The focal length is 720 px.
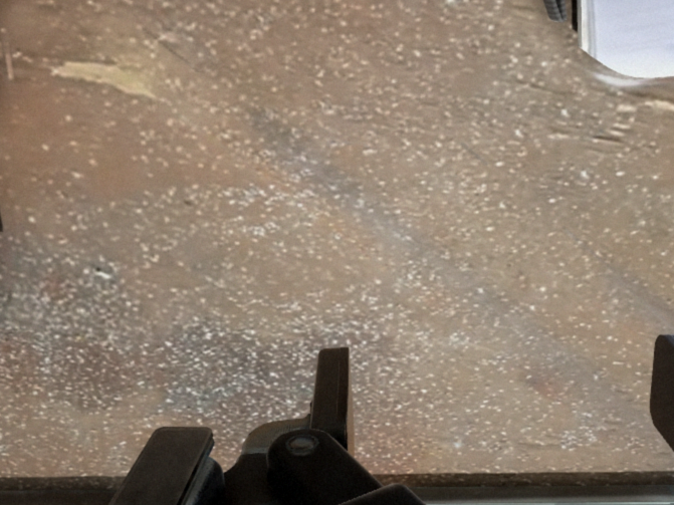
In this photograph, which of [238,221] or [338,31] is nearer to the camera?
[338,31]

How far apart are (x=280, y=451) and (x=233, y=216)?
28.0 cm

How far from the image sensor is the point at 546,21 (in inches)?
13.17

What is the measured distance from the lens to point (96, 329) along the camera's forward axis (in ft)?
1.392

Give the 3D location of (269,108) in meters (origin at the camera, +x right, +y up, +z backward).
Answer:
(-0.034, 0.072, -0.359)

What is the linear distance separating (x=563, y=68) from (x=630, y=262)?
117 mm

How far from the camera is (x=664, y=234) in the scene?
1.253 ft

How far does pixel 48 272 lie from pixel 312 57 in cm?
19.4

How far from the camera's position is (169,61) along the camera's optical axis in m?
0.351

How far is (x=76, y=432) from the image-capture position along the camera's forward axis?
18.14 inches

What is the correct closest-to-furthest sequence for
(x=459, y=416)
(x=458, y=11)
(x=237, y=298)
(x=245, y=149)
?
(x=458, y=11), (x=245, y=149), (x=237, y=298), (x=459, y=416)

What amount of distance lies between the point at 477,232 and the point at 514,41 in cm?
10.1

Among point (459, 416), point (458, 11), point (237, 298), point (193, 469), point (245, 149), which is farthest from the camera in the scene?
point (459, 416)

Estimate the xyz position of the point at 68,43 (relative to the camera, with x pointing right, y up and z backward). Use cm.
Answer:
(-13.0, 10.1, -34.9)

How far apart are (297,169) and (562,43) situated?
14.4 cm

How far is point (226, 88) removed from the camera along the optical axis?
1.167 feet

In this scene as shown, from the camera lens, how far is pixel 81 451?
46.8 centimetres

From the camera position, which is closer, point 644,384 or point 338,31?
point 338,31

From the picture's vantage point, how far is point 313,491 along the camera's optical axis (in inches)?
4.14

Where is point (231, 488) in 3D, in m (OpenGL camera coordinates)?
(-0.017, -0.038, -0.117)

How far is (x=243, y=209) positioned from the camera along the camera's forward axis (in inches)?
15.17

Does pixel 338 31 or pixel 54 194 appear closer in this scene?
pixel 338 31

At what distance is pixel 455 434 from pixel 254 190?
20.0cm
